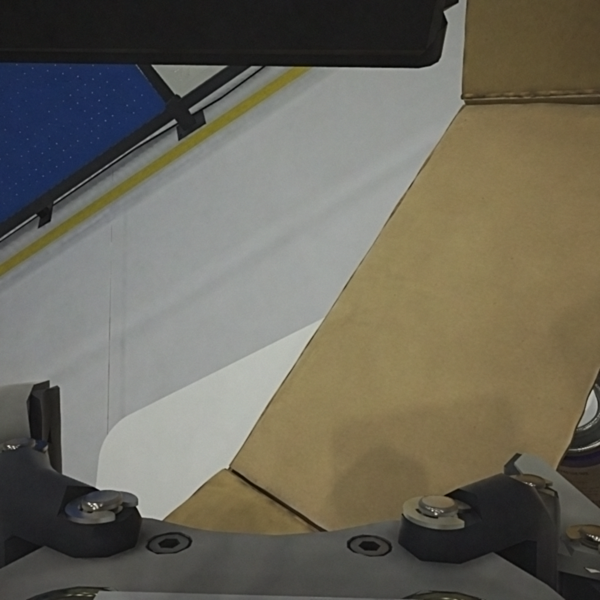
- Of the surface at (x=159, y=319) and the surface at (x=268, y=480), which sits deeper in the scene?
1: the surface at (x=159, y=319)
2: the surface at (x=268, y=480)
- 1: the surface at (x=159, y=319)
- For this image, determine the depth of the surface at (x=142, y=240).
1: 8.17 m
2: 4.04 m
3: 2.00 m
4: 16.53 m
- 3: 2.00 m
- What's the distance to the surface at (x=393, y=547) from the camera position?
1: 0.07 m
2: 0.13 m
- 1: 0.07 m
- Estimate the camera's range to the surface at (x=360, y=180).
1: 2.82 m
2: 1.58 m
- 2: 1.58 m
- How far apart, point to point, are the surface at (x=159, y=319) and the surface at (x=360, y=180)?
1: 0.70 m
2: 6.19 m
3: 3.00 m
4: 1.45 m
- 1: 0.70 m
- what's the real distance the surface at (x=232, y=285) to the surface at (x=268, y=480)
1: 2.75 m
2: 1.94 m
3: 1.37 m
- 3: 1.37 m
